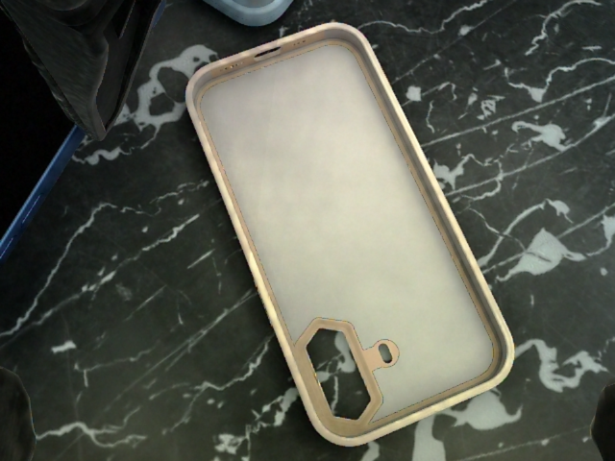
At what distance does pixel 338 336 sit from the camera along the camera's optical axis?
0.769 ft

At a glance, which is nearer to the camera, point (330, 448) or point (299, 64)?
point (330, 448)

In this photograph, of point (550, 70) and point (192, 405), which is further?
point (550, 70)

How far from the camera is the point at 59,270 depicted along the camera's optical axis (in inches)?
9.54

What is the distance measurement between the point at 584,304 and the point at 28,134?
19.8 centimetres

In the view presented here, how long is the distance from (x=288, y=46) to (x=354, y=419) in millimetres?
145

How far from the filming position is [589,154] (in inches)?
9.87

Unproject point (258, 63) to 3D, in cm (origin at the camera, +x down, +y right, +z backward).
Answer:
(-6.7, -2.0, -25.8)

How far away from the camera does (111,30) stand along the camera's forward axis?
0.164 m

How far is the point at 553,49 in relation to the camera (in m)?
0.263

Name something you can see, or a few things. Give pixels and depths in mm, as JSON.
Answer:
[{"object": "blue phone case", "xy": [251, 13], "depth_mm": 256}, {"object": "cream phone case", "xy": [372, 192], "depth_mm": 244}]

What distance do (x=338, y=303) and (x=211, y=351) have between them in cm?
5.0

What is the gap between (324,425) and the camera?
222mm

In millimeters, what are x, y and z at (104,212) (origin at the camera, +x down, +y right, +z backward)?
(-7, -79, -248)

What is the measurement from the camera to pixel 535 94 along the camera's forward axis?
258mm

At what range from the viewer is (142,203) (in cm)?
24.9

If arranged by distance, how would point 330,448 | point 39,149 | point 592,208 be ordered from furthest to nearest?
point 592,208
point 330,448
point 39,149

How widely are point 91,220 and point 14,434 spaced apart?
16.7cm
